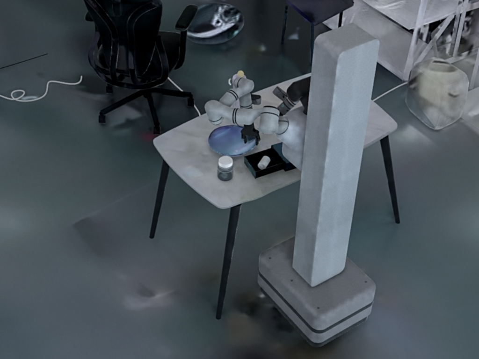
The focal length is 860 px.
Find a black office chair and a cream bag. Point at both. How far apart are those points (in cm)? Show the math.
Black office chair: pixel (159, 53), depth ≈ 531.1 cm
Cream bag: pixel (434, 93), depth ≈ 560.6 cm
Difference across the image ≈ 178.3 cm
Depth difference = 560.6 − 531.1 = 29.5 cm
Total distance = √(difference across the image² + depth difference²) = √(178.3² + 29.5²) = 180.7 cm
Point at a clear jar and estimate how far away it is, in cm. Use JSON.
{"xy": [224, 172], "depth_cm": 414.8}
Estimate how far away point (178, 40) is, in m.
5.659
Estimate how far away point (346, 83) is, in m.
3.517
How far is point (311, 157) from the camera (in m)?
3.833
